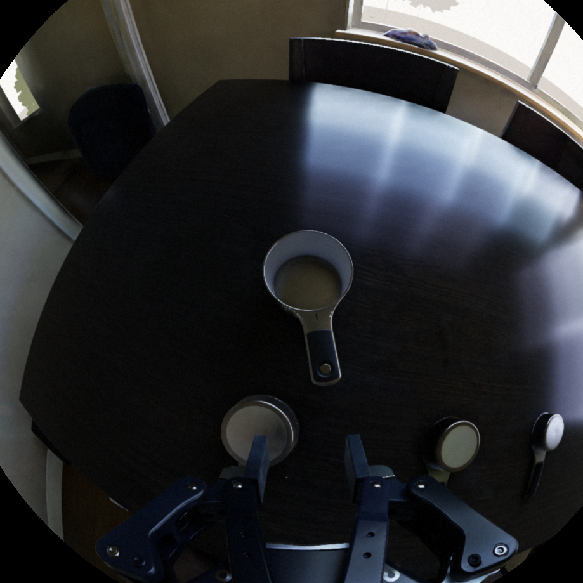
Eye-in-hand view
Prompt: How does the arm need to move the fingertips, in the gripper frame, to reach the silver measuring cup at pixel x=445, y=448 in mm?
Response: 135 millimeters right; 68 millimeters down; 53 millimeters forward

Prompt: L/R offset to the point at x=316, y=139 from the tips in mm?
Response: 18 millimeters right

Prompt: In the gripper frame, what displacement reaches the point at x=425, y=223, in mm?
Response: 168 millimeters right; 173 millimeters up; 197 millimeters forward

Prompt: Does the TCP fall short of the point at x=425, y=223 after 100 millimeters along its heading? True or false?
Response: true

